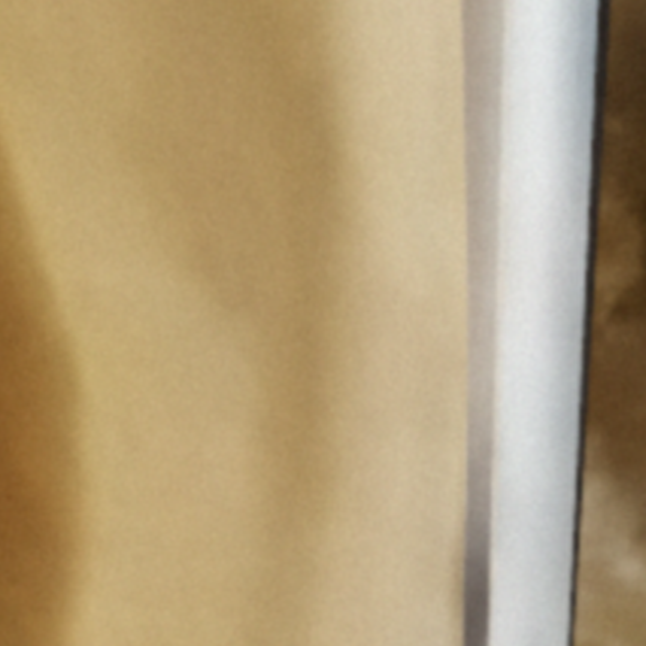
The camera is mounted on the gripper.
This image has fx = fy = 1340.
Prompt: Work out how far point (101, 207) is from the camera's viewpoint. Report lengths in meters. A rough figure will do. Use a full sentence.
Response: Seen from the camera, point (101, 207) lies at a depth of 0.12 meters.

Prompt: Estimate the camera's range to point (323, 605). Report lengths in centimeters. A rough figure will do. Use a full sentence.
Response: In camera coordinates, point (323, 605) has a depth of 12 centimeters.

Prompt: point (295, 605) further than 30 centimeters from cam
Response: No.

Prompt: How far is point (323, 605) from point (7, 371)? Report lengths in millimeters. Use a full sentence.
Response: The straight-line distance between point (323, 605) and point (7, 371) is 37 millimeters.

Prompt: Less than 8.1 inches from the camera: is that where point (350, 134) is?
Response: Yes.

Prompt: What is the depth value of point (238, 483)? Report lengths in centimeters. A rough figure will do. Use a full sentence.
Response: The camera sees point (238, 483) at a depth of 12 centimeters.

